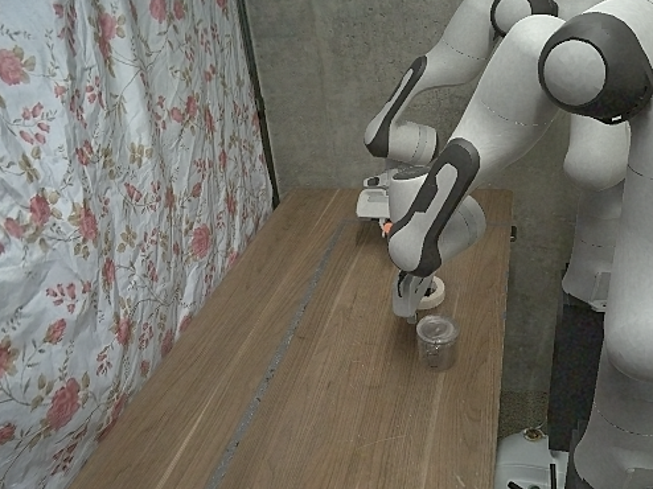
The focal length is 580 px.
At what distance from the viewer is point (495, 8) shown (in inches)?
42.64

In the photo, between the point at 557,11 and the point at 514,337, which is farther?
the point at 514,337

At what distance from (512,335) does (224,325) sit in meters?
1.168

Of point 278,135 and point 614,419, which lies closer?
point 614,419

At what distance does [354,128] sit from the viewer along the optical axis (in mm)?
1844

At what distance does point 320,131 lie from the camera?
1.883 meters

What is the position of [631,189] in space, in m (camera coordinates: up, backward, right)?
(0.063, -0.671, 0.351)

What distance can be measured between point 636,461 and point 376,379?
1.584ft

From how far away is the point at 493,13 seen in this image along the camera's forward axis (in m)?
1.088

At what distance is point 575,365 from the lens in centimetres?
137.4

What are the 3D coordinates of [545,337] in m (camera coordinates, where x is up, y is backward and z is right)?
(-0.332, -2.059, 0.778)

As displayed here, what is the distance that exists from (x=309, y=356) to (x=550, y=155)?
38.38 inches

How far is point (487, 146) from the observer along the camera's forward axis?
77.5 centimetres

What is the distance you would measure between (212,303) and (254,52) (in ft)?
2.700

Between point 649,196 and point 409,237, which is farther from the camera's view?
point 409,237

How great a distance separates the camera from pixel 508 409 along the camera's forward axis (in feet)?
7.022

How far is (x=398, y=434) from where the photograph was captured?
1042mm
